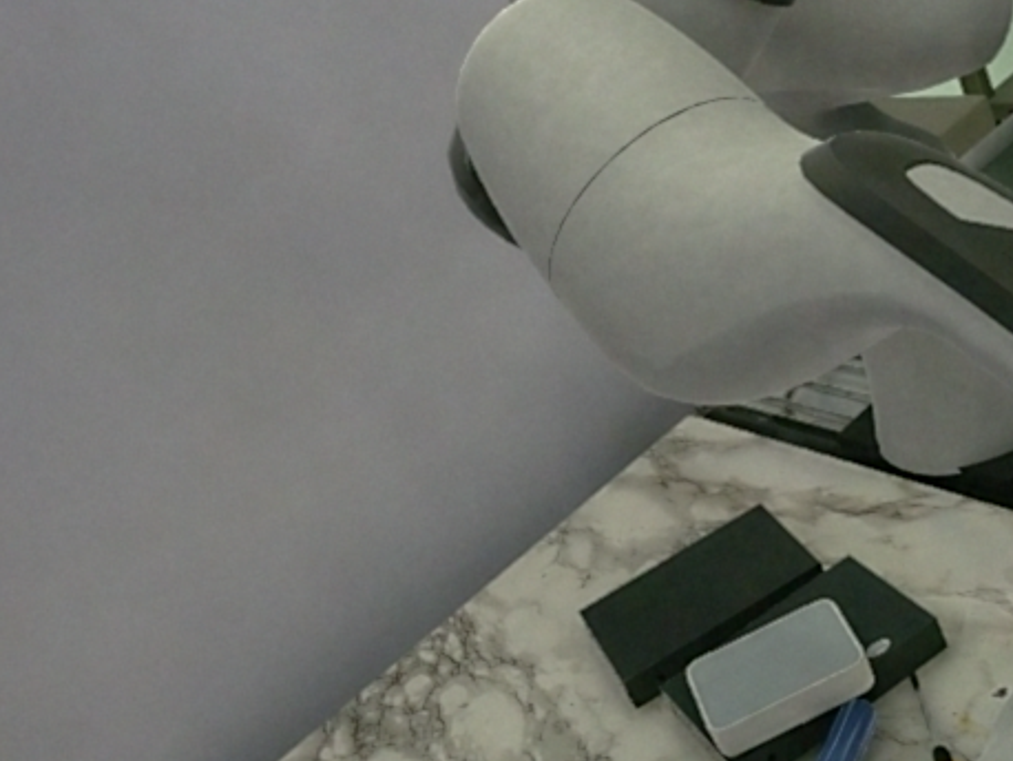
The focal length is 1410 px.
How far does the grey flat box near (806, 649) extend at its longest?
10.3 cm
Please report the distance between the lens and the grey flat box near (806, 649).
87.0 cm
